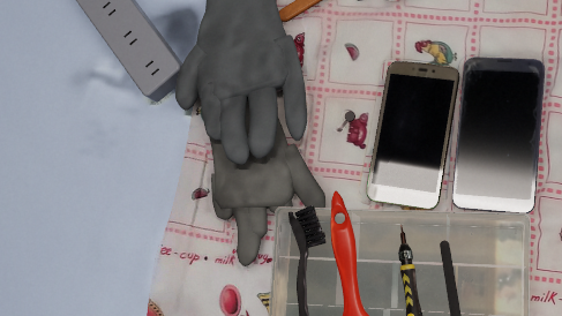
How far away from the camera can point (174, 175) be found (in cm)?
78.7

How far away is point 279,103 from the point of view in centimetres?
76.5

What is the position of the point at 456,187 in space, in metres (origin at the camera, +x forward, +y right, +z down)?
(0.686, 0.173, 0.029)

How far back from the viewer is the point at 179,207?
2.540 ft

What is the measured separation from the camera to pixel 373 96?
2.418 ft

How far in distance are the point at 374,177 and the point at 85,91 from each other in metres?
0.357

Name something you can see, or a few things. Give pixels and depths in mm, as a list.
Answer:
- gold phone (412, 151): 704 mm
- small black brush (300, 237): 665 mm

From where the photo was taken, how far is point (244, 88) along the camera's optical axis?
0.741 meters

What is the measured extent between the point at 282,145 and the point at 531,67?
263 millimetres

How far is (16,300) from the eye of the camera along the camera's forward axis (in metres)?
0.813

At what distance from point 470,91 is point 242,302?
318 millimetres

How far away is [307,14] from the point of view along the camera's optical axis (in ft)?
2.551

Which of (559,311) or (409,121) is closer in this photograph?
(559,311)

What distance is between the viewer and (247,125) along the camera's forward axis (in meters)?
0.751

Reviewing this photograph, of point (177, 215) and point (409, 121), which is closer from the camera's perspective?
point (409, 121)

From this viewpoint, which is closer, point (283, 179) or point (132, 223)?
point (283, 179)

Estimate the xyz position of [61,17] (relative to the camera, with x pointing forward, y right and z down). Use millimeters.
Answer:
(871, -259, -166)

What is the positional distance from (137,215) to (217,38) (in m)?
0.212
